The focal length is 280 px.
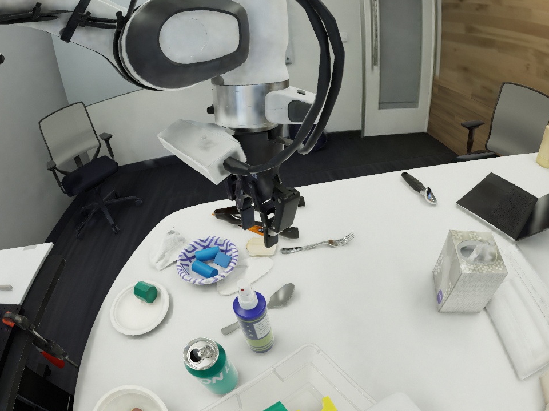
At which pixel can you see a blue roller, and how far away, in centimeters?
[207,272], 58.8 centimeters

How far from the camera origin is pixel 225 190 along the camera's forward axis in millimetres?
2347

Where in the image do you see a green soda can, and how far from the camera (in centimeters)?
(209,366), 32.3 centimeters

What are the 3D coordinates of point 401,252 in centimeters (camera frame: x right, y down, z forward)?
(30.8, 11.4, 61.5)

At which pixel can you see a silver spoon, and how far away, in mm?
(287, 291), 550 mm

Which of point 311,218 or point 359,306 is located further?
point 311,218

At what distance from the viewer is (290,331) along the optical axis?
1.590 ft

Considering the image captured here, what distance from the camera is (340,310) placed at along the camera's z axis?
1.674 feet

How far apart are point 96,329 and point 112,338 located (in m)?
0.057

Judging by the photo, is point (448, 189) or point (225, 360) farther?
point (448, 189)

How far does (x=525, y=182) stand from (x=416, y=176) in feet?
1.743

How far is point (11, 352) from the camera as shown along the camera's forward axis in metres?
0.283

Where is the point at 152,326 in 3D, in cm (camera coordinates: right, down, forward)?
(-25.1, 24.8, 49.0)

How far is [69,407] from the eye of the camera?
395mm

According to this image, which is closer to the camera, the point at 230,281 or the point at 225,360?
the point at 225,360

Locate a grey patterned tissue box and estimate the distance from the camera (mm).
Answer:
[474, 264], 395 mm

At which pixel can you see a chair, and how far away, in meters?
(93, 174), 1.797 meters

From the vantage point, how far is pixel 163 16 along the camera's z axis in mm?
163

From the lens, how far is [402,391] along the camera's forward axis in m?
0.354

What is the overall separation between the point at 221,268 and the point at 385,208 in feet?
1.602

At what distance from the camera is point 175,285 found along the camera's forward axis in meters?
0.598

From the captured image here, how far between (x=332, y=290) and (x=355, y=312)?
0.073 m

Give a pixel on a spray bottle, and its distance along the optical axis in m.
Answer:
(255, 318), 0.375 m
